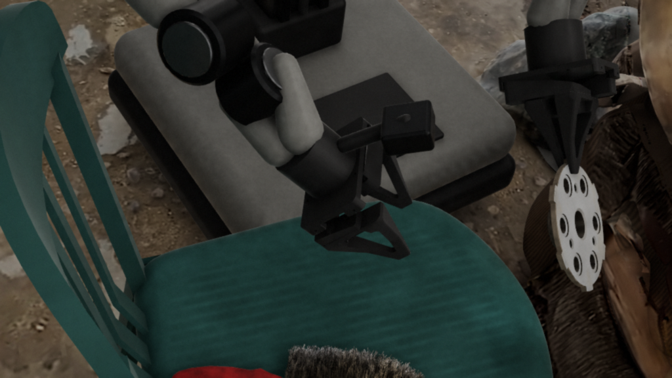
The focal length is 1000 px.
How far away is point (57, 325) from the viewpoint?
1440 mm

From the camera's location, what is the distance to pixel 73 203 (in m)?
0.84

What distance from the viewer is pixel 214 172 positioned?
1400 mm

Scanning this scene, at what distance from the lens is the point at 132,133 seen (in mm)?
1692

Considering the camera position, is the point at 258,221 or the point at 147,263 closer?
the point at 147,263

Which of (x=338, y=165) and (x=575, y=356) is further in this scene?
(x=575, y=356)

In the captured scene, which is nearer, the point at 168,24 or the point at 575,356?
the point at 168,24

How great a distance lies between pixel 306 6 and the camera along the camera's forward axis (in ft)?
4.83

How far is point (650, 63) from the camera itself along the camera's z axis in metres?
1.25

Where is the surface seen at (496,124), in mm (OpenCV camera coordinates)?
(240, -97, 1505)

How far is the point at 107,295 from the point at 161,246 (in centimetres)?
11.9

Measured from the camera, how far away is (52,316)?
4.753ft

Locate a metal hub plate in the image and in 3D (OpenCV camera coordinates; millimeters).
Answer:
(575, 218), at (235, 29, 987)

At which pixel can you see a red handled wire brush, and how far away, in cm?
[299,369], 96.5 cm

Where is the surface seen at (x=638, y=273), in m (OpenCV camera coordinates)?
(0.429, 0.121, 1.428)

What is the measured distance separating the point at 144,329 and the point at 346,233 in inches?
10.04

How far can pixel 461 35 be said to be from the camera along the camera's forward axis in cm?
192.5

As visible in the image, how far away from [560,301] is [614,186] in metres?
0.21

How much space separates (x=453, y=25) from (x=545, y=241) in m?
0.56
